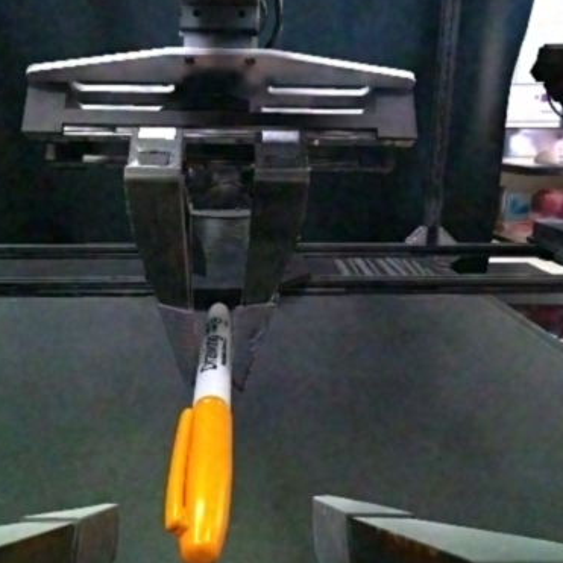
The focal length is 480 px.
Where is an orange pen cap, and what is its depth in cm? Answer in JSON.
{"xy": [205, 536], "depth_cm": 9.9}
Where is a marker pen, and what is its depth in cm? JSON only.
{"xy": [216, 381], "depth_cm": 15.5}
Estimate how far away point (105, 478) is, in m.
0.280
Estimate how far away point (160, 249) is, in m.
0.166
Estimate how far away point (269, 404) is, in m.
0.354
